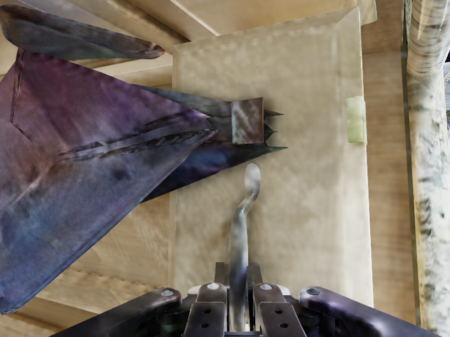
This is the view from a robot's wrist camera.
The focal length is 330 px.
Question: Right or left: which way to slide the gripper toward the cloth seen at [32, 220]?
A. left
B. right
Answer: A

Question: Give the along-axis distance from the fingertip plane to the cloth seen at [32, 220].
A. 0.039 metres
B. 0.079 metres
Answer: A

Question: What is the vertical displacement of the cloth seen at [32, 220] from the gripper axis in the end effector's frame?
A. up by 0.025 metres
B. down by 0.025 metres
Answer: A

